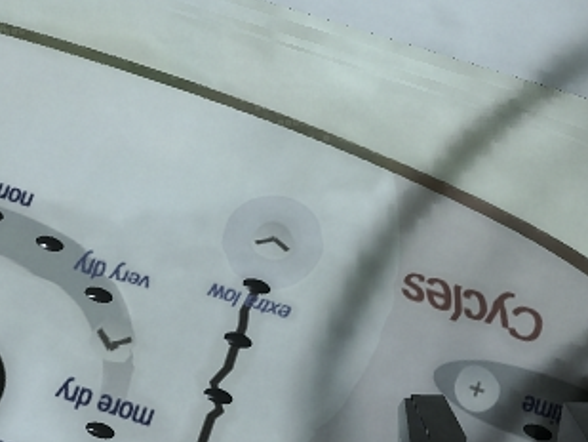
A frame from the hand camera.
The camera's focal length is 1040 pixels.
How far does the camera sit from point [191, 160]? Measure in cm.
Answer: 23.2
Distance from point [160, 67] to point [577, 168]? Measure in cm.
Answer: 9.7
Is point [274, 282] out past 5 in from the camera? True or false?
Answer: true
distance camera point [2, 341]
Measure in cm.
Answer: 21.9
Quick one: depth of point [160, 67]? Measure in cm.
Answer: 24.0
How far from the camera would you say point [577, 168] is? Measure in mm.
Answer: 232
